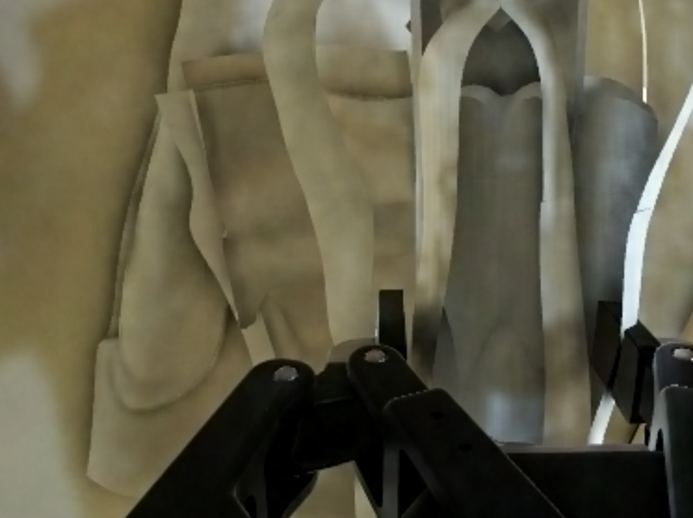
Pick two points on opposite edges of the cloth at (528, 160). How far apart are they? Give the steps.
Real size ≈ 6.6 cm
Endpoints: (414, 129), (657, 196)
Size in pixels = √((657 - 414)² + (196 - 129)²) = 252 px
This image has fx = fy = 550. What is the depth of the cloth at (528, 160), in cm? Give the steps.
Distance = focal length · real size / size in pixels = 550 · 6.6 / 252 = 14.4 cm
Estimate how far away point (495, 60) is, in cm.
17.0
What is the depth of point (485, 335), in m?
0.18
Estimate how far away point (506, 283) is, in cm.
17.4
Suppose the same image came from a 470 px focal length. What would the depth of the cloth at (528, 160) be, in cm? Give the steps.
Distance = focal length · real size / size in pixels = 470 · 6.6 / 252 = 12.3 cm
